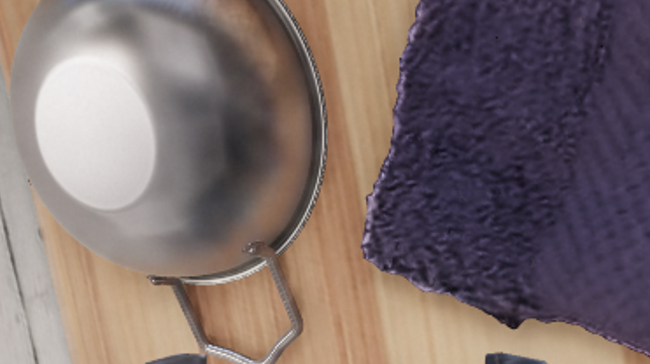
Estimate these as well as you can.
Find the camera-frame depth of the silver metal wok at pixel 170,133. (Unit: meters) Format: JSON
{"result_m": 0.263}
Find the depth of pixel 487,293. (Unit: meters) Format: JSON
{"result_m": 0.255}
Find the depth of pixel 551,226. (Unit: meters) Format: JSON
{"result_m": 0.243}
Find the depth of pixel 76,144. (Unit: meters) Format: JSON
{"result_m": 0.277}
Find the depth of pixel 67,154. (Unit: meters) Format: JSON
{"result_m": 0.279}
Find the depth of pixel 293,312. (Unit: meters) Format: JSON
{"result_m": 0.291}
